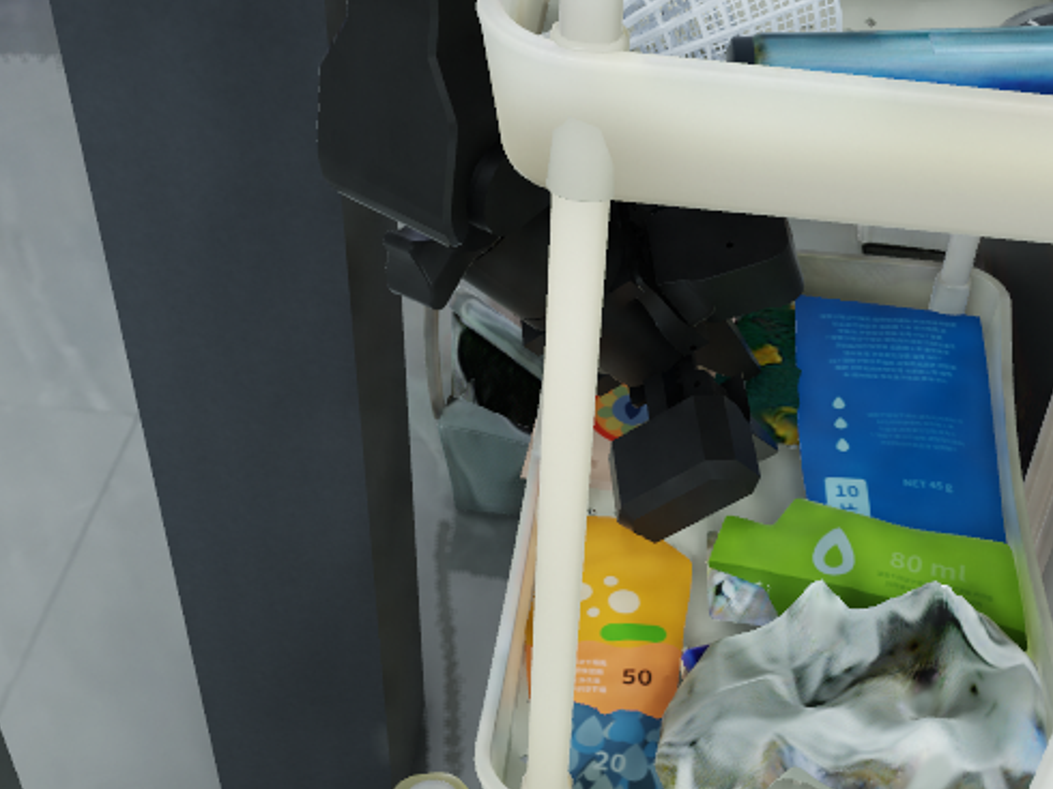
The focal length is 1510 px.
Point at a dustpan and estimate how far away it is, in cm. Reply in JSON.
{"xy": [484, 482], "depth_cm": 153.4}
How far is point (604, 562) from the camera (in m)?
0.67
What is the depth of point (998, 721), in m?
0.59
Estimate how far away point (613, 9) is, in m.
0.34
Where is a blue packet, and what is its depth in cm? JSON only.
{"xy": [869, 403], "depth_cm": 75.4}
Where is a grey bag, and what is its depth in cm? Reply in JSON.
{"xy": [899, 706], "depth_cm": 60.2}
